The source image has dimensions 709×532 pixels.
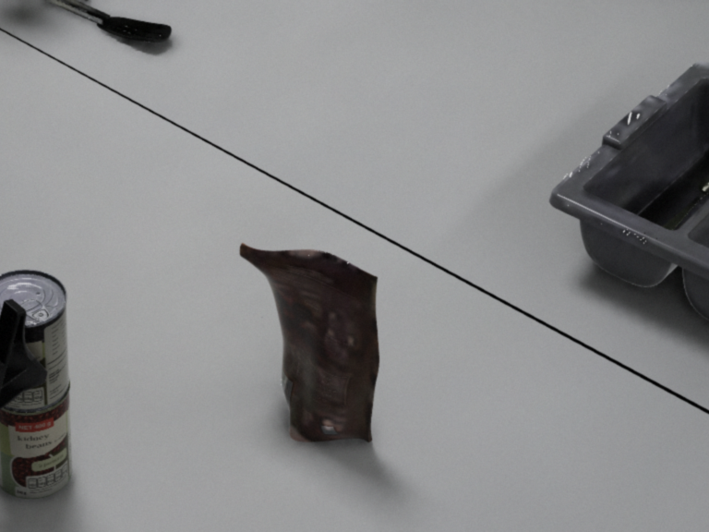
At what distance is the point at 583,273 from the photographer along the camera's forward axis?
2414mm

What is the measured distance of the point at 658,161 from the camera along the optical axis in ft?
8.220

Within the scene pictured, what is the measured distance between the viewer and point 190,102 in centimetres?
261.3

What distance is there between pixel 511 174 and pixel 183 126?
1.216 ft

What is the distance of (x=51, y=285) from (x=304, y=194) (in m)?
0.520

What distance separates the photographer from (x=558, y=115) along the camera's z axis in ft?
8.628

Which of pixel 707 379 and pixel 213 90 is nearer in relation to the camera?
pixel 707 379

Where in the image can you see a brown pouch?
(318, 397)

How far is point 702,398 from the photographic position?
227.4 centimetres

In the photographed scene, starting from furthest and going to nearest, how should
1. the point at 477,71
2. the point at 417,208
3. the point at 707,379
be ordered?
the point at 477,71, the point at 417,208, the point at 707,379

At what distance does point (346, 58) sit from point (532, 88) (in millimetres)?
220

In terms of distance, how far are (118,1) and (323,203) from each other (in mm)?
449

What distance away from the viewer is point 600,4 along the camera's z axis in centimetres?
281.4

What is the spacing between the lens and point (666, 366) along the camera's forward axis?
230.8 cm

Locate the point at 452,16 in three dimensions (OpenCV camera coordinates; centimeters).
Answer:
(11.8, -30.1, 277.7)

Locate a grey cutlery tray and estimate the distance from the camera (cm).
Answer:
(691,123), 254.7 cm

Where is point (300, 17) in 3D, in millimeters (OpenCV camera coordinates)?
(-65, -298, 2758)

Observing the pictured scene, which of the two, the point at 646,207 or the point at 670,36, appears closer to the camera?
the point at 646,207

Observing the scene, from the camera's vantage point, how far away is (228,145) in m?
2.554
